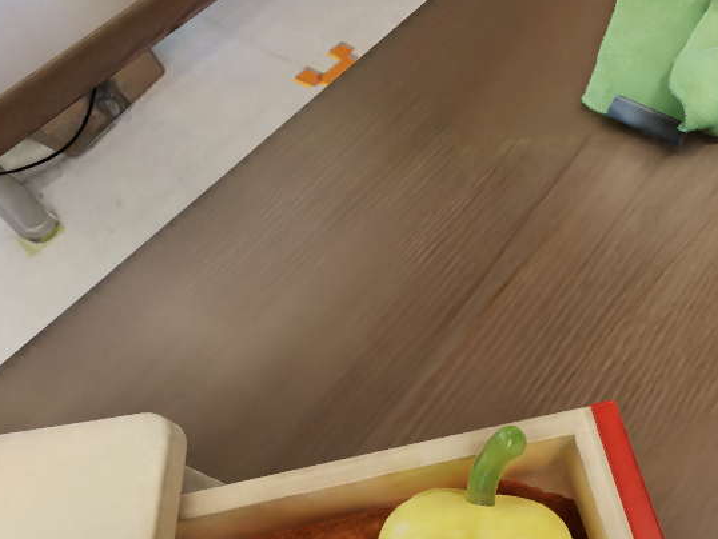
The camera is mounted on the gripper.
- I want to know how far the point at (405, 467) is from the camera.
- I'd estimate 146 mm.
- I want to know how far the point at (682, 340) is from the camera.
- I'd estimate 228 mm.
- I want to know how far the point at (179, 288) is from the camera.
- I'd estimate 315 mm.
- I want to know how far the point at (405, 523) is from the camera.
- I'd estimate 127 mm.
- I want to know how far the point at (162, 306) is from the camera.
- I'd estimate 312 mm.
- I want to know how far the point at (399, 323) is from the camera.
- I'd estimate 270 mm.
